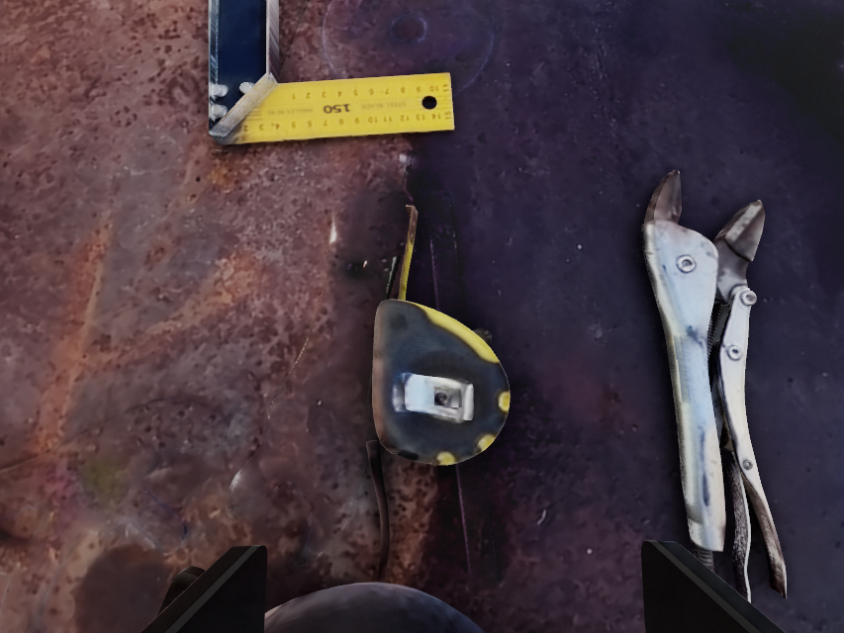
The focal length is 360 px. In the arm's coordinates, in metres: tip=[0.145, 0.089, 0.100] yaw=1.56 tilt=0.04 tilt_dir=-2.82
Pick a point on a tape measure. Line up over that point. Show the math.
Tape measure: at (444, 415)
Going straight down, the gripper lands at: (450, 452)
Gap right in the image ~ -0.002 m
Gap up in the image ~ 0.025 m
Image right, in the arm's axes = (cos(yaw), sin(yaw)) = (cos(1.56), sin(1.56)) = (0.011, 1.000)
Image up, in the arm's axes = (-sin(yaw), cos(yaw)) = (-1.000, 0.011)
Move = gap right * image right + gap up * image up = -0.002 * (0.011, 1.000) + 0.025 * (-1.000, 0.011) = (-0.025, -0.002) m
Target = tip + move = (0.145, 0.089) + (-0.025, -0.002) = (0.120, 0.087) m
Length of the move = sqrt((-0.025)**2 + (-0.002)**2) = 0.025 m
Lined up to begin with (within 0.02 m)? 0.025 >= 0.02, so no
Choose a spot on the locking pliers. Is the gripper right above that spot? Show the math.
Locking pliers: at (709, 430)
Going straight down, the gripper lands at: (450, 452)
Gap right in the image ~ 0.133 m
Gap up in the image ~ 0.015 m
Image right, in the arm's axes = (cos(yaw), sin(yaw)) = (cos(1.56), sin(1.56)) = (0.011, 1.000)
Image up, in the arm's axes = (-sin(yaw), cos(yaw)) = (-1.000, 0.011)
Move = gap right * image right + gap up * image up = 0.133 * (0.011, 1.000) + 0.015 * (-1.000, 0.011) = (-0.014, 0.133) m
Target = tip + move = (0.145, 0.089) + (-0.014, 0.133) = (0.131, 0.222) m
Length of the move = sqrt((-0.014)**2 + 0.133**2) = 0.134 m
Lined up (within 0.02 m)? 0.134 >= 0.02, so no
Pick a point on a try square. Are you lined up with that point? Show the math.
Try square: at (233, 66)
Going straight down, the gripper lands at: (450, 452)
Gap right in the image ~ -0.136 m
Gap up in the image ~ 0.232 m
Image right, in the arm's axes = (cos(yaw), sin(yaw)) = (cos(1.56), sin(1.56)) = (0.011, 1.000)
Image up, in the arm's axes = (-sin(yaw), cos(yaw)) = (-1.000, 0.011)
Move = gap right * image right + gap up * image up = -0.136 * (0.011, 1.000) + 0.232 * (-1.000, 0.011) = (-0.233, -0.133) m
Target = tip + move = (0.145, 0.089) + (-0.233, -0.133) = (-0.088, -0.044) m
Length of the move = sqrt((-0.233)**2 + (-0.133)**2) = 0.268 m
Lined up (within 0.02 m)? 0.268 >= 0.02, so no
